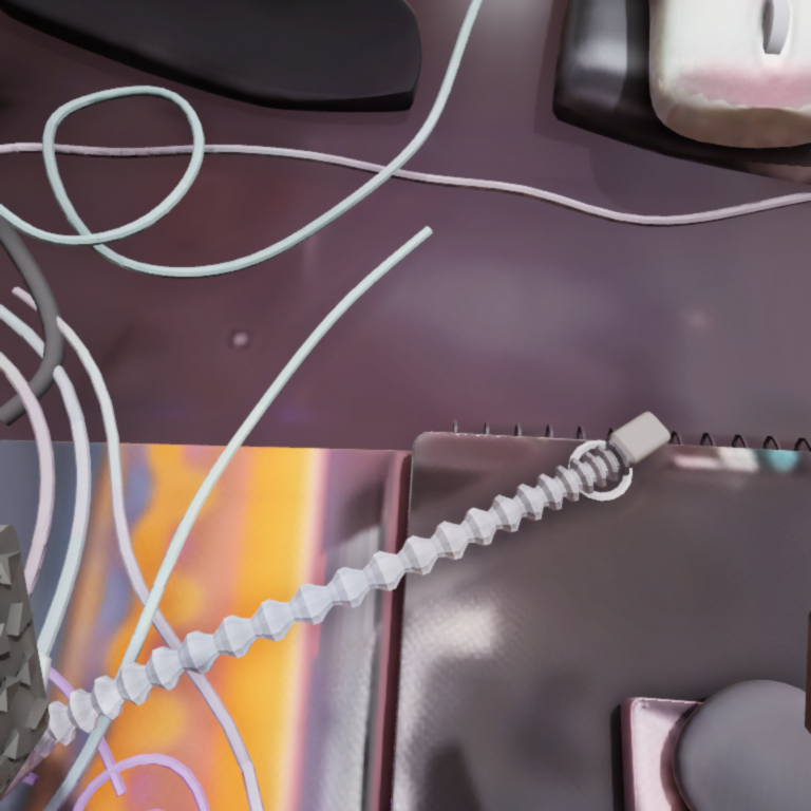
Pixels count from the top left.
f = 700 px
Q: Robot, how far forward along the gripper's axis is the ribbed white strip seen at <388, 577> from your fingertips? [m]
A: Estimated 0.086 m.
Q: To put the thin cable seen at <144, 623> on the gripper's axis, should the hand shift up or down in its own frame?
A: It's down.
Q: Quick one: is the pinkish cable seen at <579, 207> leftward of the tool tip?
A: no
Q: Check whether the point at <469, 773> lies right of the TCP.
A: yes
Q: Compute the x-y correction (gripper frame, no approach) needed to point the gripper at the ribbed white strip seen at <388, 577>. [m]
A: It's 0.007 m to the left and 0.046 m down in the gripper's frame.
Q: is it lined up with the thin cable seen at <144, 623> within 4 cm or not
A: no
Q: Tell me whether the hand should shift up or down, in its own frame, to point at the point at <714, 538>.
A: To aim directly at the point at <714, 538>, the end effector must shift, in its own frame, down.
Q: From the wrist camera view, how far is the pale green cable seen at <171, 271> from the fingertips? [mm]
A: roughly 185 mm
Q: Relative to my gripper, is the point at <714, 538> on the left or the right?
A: Looks like right.
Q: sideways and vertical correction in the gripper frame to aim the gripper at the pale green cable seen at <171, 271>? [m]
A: The alignment correction needed for the pale green cable seen at <171, 271> in the gripper frame is 0.078 m to the left and 0.017 m up.
